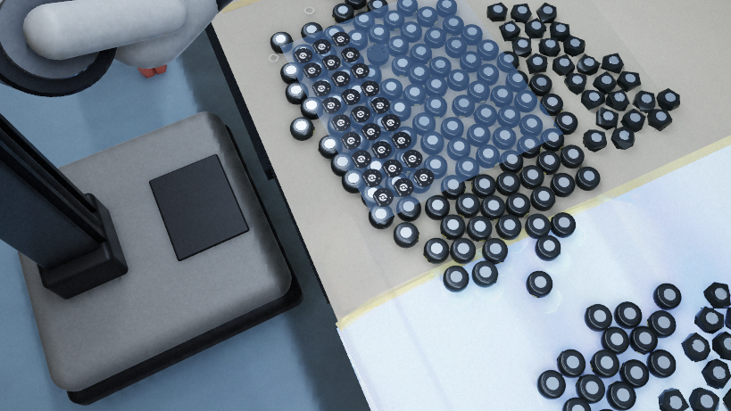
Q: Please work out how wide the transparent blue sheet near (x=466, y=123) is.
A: 10 inches
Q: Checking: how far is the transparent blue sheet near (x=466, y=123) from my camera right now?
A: 32 inches
